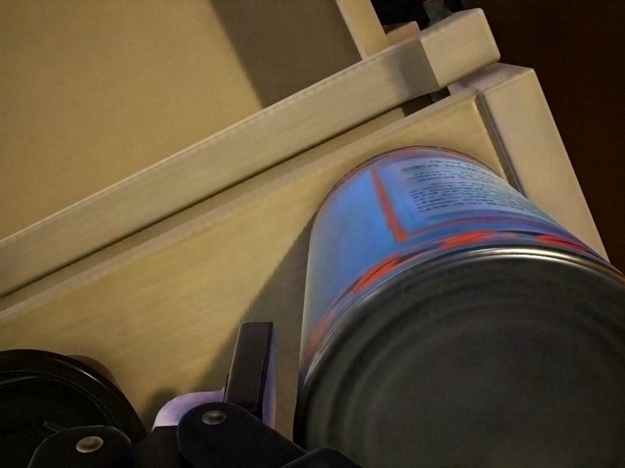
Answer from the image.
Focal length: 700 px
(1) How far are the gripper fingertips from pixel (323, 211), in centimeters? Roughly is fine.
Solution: about 6 cm
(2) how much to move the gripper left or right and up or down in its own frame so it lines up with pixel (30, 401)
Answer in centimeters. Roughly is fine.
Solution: 14 cm left, 6 cm down
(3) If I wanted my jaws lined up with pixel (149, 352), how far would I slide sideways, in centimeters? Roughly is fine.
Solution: 9 cm left
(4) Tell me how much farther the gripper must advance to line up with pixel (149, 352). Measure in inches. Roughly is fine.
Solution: about 3 in
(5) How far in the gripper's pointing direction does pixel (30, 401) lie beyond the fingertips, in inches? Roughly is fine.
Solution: about 3 in
